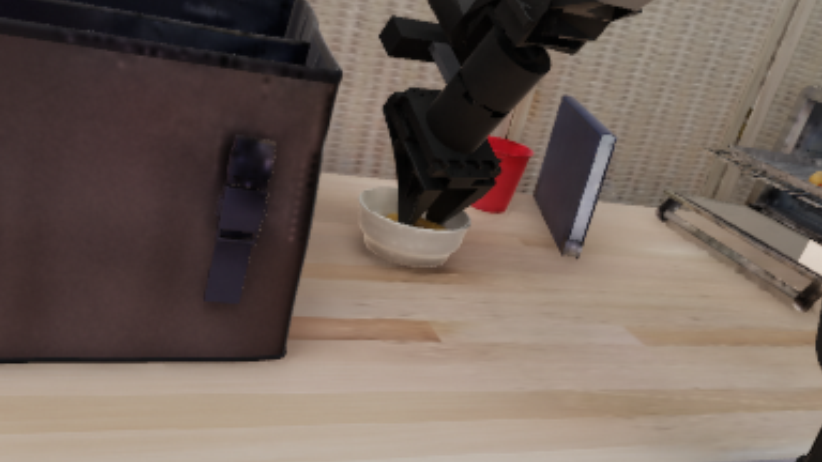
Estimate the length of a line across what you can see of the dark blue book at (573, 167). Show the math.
True size ≈ 14.9 cm
Edges: (553, 239), (590, 113)
Size in pixels = √((590 - 553)² + (239 - 113)²) = 131 px
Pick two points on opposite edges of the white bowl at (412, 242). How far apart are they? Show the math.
True size ≈ 9.8 cm
Edges: (359, 213), (458, 245)
Size in pixels = √((458 - 359)² + (245 - 213)²) = 104 px
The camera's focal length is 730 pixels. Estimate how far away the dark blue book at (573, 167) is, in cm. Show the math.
Depth = focal length · true size / size in pixels = 730 · 14.9 / 131 = 83.0 cm
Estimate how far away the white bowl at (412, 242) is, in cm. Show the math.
Depth = focal length · true size / size in pixels = 730 · 9.8 / 104 = 68.8 cm
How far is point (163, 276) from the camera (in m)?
0.437
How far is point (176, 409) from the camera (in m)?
0.427
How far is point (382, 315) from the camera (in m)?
0.591
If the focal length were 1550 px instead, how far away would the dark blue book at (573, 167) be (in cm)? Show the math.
Depth = focal length · true size / size in pixels = 1550 · 14.9 / 131 = 176.3 cm
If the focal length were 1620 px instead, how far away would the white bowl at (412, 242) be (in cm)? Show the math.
Depth = focal length · true size / size in pixels = 1620 · 9.8 / 104 = 152.7 cm
